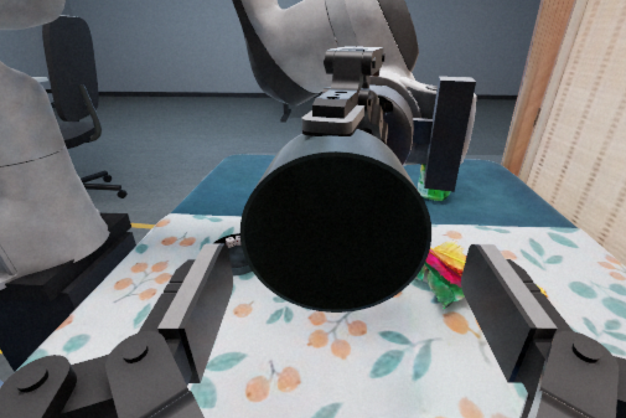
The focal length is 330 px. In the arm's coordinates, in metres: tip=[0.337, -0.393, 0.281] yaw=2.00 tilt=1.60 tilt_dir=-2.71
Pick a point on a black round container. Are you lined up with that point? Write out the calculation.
Black round container: pixel (336, 196)
Going straight down, the gripper lands: below the picture
Error right in the picture ~ -0.001 m
Error up in the picture ~ 0.074 m
Picture right, in the arm's axes = (cos(yaw), sin(yaw)) = (cos(2.00), sin(2.00)) = (-0.416, 0.909)
Picture up, in the arm's axes = (-sin(yaw), cos(yaw)) = (-0.909, -0.416)
Move = error right * picture right + error up * picture up = -0.001 * (-0.416, 0.909) + 0.074 * (-0.909, -0.416) = (-0.067, -0.032) m
Goal = tip + move = (0.337, -0.393) + (-0.067, -0.032) = (0.270, -0.425) m
Length of the move = sqrt((-0.067)**2 + (-0.032)**2) = 0.074 m
Lined up (within 0.02 m)? 0.074 >= 0.02, so no
